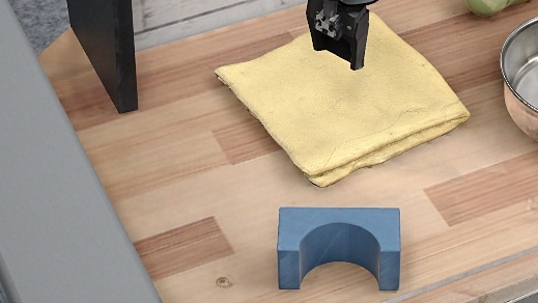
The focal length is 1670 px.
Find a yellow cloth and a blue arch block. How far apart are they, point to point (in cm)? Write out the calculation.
Yellow cloth: at (342, 104), depth ≈ 93.3 cm
Blue arch block: at (375, 241), depth ≈ 83.1 cm
Gap in the image plane ≈ 6.9 cm
Depth gap = 93.3 - 83.1 = 10.2 cm
Straight-line distance = √(gap in the image plane² + depth gap²) = √(6.9² + 10.2²) = 12.3 cm
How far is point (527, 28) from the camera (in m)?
0.96
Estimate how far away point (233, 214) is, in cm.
88.3
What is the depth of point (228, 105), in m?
0.95
